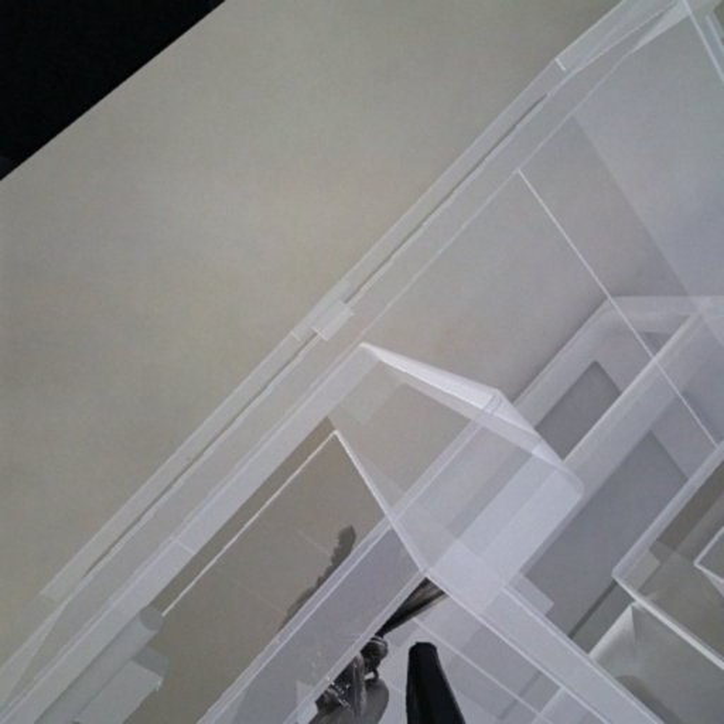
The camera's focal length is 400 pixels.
Which object, the point at column 676, row 676 or the point at column 184, row 152, has more distance to the camera? Reply in plain English.
Answer: I'd go with the point at column 184, row 152.
how far away is the point at column 371, row 185 from the camera in this shot
Measure in centimeters. Reply in plain English.
Answer: Around 25.4 cm.
Estimate how far from the lens the point at column 139, row 149 is. Measure in centimeters. Reply in plain English.
Answer: About 22.0 cm from the camera.
Judging from the image, how far is the point at column 139, row 149 from the point at column 184, row 152? Measure in centimeters. Reply in plain English.
Answer: That's roughly 2.3 cm.
